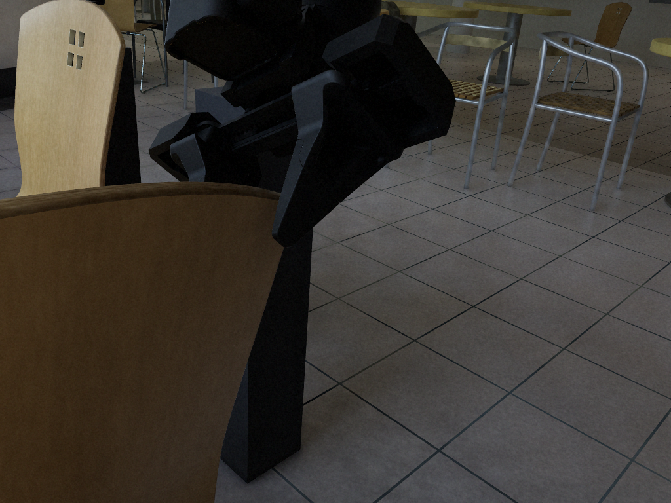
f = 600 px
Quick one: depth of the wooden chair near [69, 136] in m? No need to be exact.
1.1 metres.
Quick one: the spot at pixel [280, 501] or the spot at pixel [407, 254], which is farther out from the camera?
The spot at pixel [407, 254].
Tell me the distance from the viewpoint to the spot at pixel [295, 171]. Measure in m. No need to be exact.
0.3 metres.
